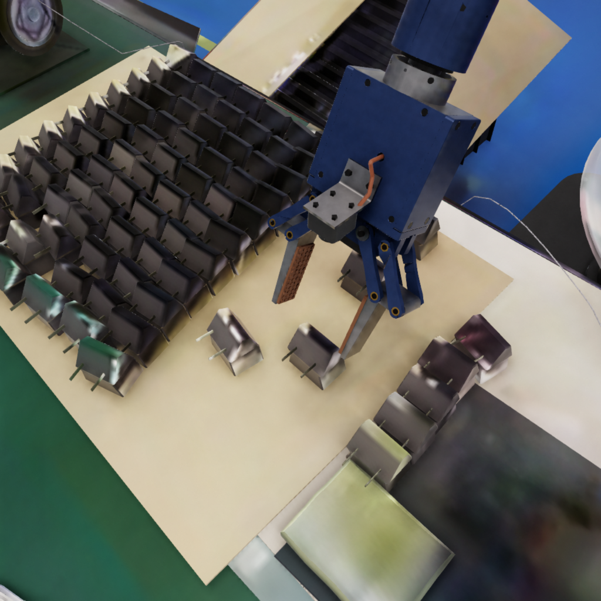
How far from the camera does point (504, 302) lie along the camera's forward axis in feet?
1.775

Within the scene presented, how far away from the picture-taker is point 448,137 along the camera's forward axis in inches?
13.01

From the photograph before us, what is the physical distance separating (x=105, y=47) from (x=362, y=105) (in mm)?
616

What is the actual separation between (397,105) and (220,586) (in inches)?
13.89

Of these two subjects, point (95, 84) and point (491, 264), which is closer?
point (491, 264)

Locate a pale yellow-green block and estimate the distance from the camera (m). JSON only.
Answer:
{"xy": [347, 513], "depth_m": 0.416}

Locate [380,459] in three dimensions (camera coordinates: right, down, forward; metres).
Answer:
(0.058, 0.116, 0.418)

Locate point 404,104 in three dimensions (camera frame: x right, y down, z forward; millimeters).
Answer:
(62, -116, 340)

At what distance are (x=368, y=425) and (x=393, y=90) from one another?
0.232 m

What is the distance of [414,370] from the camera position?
1.470 feet

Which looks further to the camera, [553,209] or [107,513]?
[553,209]

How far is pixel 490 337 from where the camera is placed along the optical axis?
0.469 metres

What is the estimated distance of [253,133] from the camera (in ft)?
2.077

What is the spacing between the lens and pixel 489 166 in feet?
5.637

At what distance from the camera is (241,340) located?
0.472 m

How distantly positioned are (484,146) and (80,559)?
1.665 metres

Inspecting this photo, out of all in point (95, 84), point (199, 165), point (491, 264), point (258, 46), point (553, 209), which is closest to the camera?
point (491, 264)

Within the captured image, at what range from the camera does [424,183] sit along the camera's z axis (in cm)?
34.4
